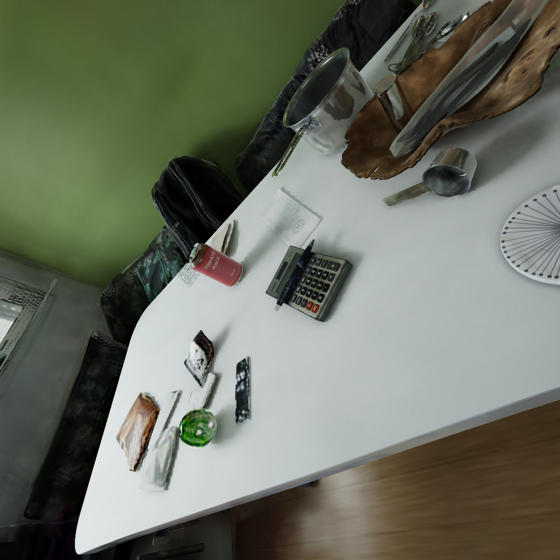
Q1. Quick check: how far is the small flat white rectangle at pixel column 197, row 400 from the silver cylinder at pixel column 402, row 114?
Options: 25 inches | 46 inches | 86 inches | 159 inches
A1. 25 inches

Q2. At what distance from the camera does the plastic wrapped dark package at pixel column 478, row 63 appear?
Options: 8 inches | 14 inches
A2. 14 inches

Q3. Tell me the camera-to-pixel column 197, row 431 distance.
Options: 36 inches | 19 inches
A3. 19 inches

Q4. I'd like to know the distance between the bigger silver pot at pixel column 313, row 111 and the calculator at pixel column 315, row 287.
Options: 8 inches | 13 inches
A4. 13 inches

